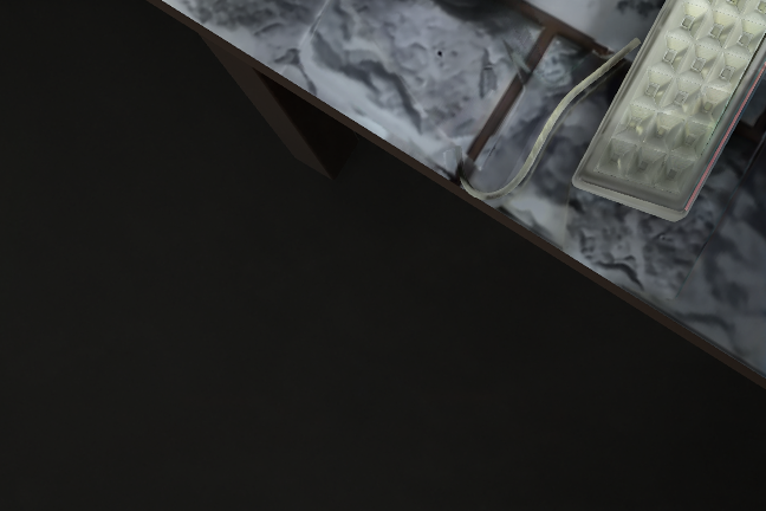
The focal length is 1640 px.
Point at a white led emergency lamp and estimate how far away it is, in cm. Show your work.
Pixel: (653, 105)
Opposite edges: (627, 71), (735, 127)
Apparent size = √((735 - 627)² + (127 - 71)²) = 122 px
True size ≈ 4.8 cm
Depth = focal length · true size / apparent size = 1640 · 4.8 / 122 = 64.5 cm
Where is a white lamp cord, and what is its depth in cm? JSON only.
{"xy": [481, 195], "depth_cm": 68.4}
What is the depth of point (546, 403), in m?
1.412
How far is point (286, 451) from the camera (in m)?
1.439
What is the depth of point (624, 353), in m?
1.409
